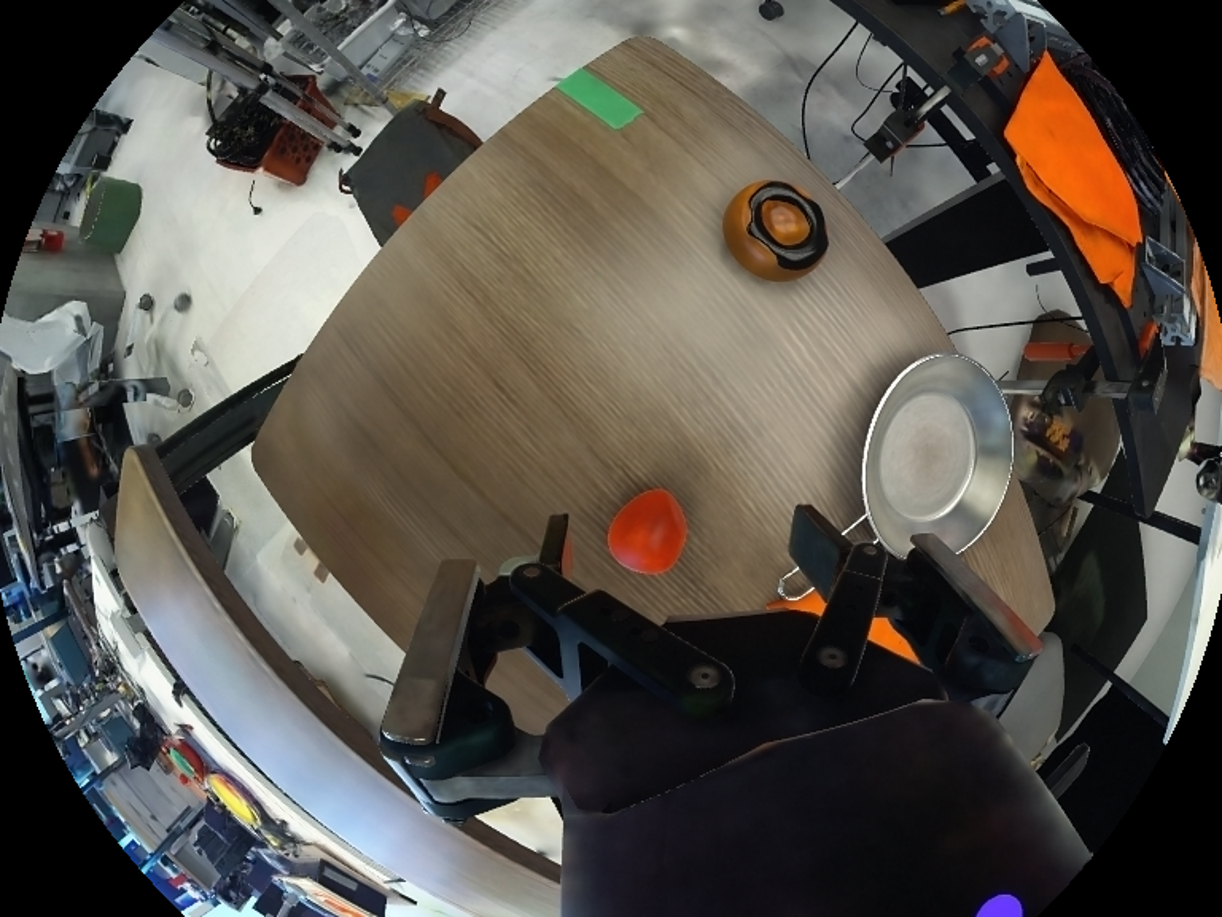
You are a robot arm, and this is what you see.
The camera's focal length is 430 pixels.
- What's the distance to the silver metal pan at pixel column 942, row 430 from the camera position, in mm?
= 230
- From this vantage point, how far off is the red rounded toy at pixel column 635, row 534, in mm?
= 219
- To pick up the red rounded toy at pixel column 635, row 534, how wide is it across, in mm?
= 41
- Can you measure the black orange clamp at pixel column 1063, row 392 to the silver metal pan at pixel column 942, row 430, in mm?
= 172
